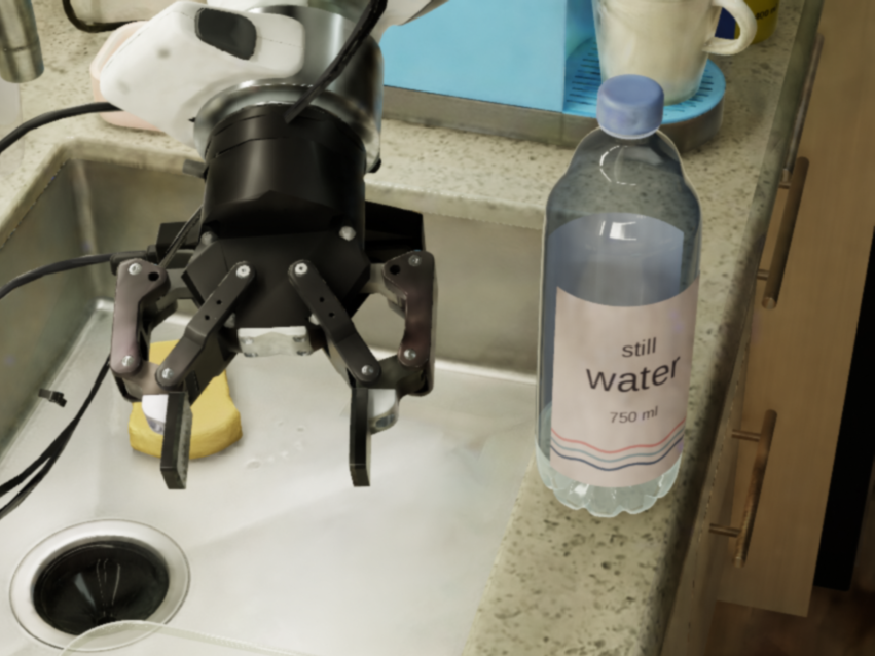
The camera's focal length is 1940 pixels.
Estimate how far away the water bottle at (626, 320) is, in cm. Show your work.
True size: about 8.0 cm
Opposite edges: (538, 316), (696, 324)
Size in pixels = sqrt((696 - 538)^2 + (324 - 316)^2) = 158 px
Distance from the camera = focal length * true size / size in pixels = 1940 * 8.0 / 158 = 98.2 cm
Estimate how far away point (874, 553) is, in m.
2.189
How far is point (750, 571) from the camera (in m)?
2.099
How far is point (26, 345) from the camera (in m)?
1.369
